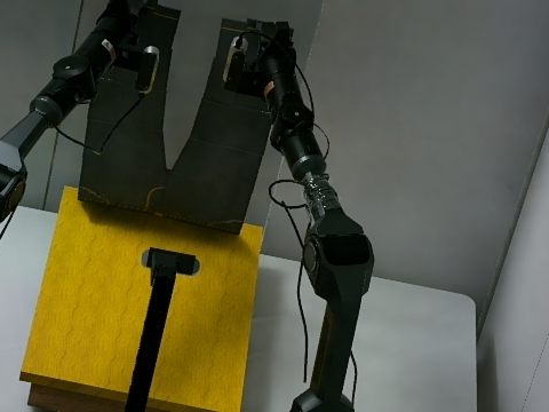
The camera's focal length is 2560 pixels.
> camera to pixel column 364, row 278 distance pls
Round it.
391 cm.
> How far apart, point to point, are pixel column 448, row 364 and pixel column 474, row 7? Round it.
63 cm.
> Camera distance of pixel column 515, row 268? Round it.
460 cm.
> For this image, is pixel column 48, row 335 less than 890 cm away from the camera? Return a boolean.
True
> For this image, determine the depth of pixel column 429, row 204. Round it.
461 cm.
